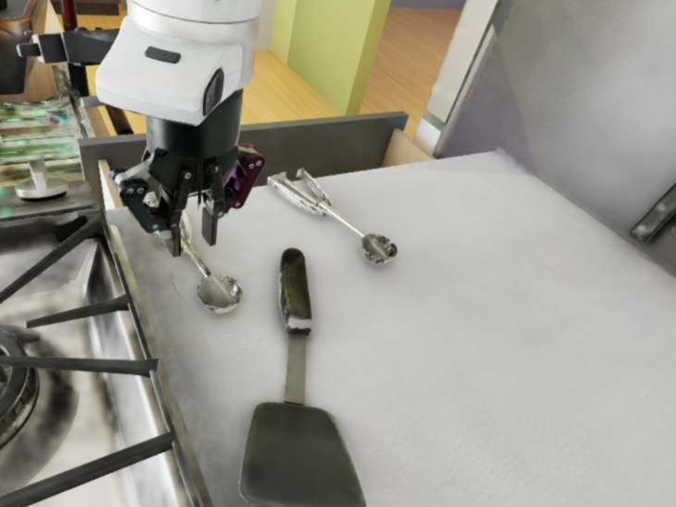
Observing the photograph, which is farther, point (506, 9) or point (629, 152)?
point (506, 9)

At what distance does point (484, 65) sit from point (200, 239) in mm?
624

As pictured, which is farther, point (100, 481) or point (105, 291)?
point (105, 291)

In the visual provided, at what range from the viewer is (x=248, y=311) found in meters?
0.433

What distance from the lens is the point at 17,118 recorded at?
2.763 feet

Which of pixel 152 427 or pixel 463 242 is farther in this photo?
pixel 463 242

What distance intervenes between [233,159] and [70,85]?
80.4 cm

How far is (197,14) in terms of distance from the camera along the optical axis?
0.847ft

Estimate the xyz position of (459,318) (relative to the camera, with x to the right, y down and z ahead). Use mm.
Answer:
(128, 70, 497)

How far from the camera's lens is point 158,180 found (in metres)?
0.353

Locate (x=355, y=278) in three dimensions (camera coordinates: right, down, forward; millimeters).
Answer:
(18, 28, 503)

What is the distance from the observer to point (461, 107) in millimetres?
889

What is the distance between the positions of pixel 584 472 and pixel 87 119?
967 mm

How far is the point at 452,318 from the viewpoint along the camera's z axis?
49.4 cm

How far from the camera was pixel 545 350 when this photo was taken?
1.615 ft

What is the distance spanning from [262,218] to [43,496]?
36.0cm

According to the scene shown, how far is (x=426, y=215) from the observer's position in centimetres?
63.0
